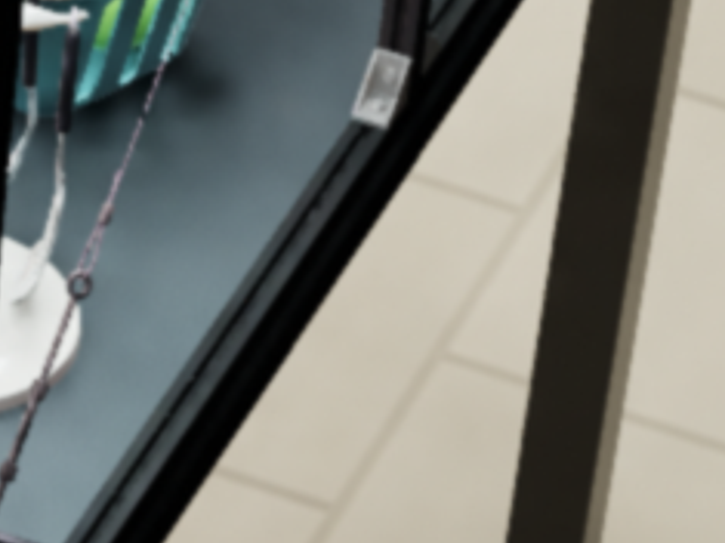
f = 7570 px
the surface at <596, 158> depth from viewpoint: 451 cm
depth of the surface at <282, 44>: 388 cm
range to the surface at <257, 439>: 483 cm
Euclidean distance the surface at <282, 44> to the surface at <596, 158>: 66 cm
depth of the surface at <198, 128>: 382 cm
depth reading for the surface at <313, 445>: 483 cm
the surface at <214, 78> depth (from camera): 386 cm
